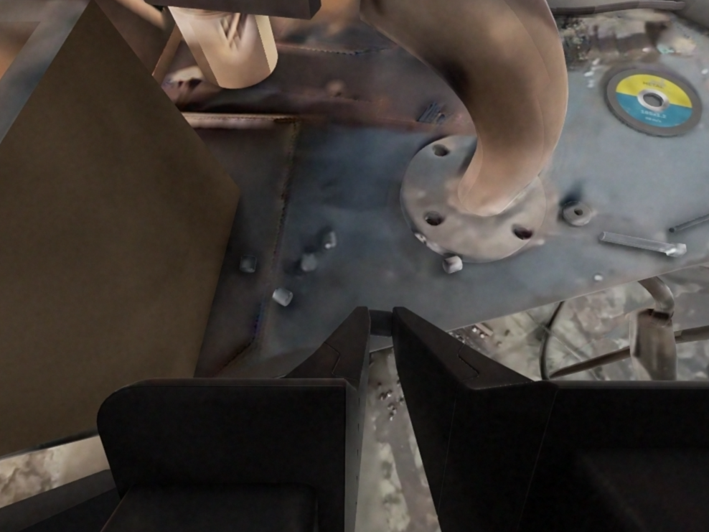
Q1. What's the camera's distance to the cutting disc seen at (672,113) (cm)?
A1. 24

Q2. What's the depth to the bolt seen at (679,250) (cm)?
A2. 19

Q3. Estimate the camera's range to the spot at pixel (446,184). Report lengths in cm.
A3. 21

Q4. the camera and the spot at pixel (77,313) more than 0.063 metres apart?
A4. yes

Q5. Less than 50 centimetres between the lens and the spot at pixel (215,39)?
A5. yes

